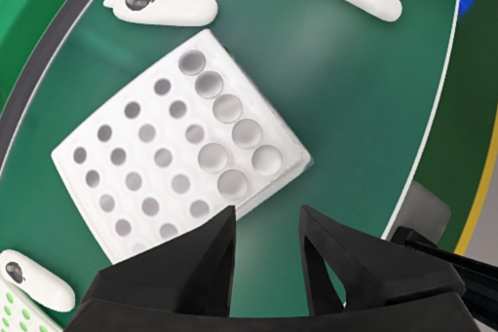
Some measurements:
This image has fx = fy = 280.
How far apart sideways are the gripper tips and the white handheld gadget near column 172, row 1, and in what direction?

I'd say 76 mm left.

How far apart sideways are the gripper tips and the round grey disc near column 236, row 188, and in what direction?

I'd say 18 mm left.

How far apart sideways are the gripper tips and the white tray near column 146, row 143, and in what direction?

I'd say 80 mm left.

How far apart sideways are the gripper tips and the spot at column 200, row 194, and in what direction?

I'd say 42 mm left.

